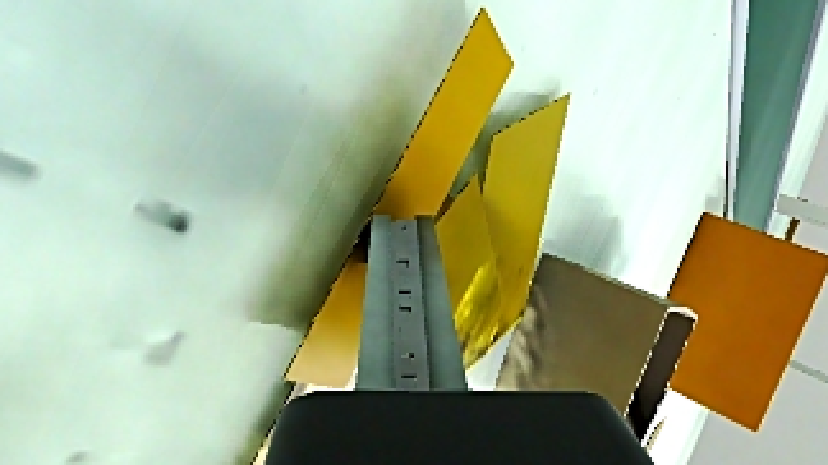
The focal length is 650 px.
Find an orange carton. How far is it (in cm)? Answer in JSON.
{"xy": [742, 376], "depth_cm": 57.7}
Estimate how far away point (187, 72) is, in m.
0.102
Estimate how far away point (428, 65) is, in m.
0.155
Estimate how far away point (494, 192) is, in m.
0.196
